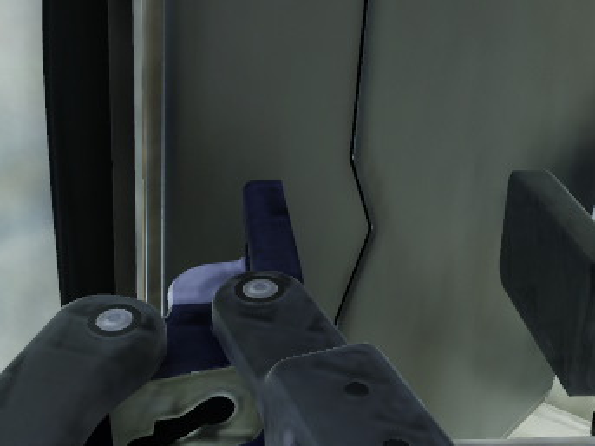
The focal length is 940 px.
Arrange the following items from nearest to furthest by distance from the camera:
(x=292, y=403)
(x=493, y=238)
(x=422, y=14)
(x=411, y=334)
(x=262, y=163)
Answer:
(x=292, y=403) → (x=262, y=163) → (x=422, y=14) → (x=411, y=334) → (x=493, y=238)

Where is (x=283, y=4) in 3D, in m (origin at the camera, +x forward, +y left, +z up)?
(0.176, 0.003, 0.041)

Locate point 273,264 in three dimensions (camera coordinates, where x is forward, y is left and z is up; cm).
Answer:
(13.0, 0.3, -0.6)

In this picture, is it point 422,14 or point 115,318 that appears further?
point 422,14

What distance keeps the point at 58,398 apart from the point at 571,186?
0.860ft

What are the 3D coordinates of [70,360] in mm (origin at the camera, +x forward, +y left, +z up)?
(104, 25, -15)

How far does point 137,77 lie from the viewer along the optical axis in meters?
0.166

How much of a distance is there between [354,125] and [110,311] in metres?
0.107

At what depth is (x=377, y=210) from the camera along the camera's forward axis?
22.7cm

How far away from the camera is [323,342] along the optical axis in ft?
0.351

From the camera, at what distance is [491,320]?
311 millimetres

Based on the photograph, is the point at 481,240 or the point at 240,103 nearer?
the point at 240,103

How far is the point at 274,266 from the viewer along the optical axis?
0.130 metres

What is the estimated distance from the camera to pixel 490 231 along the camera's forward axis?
28.5 centimetres

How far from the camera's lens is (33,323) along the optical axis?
0.174 meters

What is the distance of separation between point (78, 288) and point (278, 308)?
74 mm

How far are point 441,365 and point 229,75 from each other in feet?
0.488

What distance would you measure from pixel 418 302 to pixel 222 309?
0.153 metres

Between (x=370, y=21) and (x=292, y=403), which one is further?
(x=370, y=21)

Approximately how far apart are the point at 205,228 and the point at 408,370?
0.112m

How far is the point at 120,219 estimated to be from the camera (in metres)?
0.178

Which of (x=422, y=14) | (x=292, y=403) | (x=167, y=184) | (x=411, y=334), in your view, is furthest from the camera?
(x=411, y=334)

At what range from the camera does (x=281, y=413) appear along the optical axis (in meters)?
0.096
